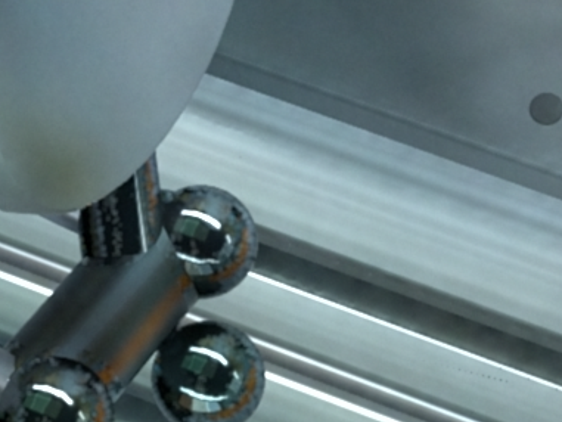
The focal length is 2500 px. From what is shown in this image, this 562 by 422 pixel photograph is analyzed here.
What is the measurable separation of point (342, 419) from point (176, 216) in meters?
0.164

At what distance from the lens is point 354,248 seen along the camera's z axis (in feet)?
1.673

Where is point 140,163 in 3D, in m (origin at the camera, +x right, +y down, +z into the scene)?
(-0.019, -0.006, 0.334)

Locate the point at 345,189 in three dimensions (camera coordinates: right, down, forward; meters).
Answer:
(0.013, -0.004, 0.514)

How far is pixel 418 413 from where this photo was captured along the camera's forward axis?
0.500 metres

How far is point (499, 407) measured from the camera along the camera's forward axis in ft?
1.626

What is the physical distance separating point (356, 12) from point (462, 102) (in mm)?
29

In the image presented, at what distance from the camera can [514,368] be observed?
20.00 inches

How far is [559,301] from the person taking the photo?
502mm

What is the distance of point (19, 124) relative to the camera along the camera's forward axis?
1.041ft

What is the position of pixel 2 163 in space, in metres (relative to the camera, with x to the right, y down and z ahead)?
(-0.035, -0.006, 0.316)

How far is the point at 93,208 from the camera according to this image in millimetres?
339

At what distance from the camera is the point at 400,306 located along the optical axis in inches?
20.27

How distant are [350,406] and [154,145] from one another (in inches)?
6.82

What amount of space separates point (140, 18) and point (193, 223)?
2.9 centimetres

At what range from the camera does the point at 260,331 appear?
50.6 centimetres

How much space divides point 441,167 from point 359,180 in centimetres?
1.7
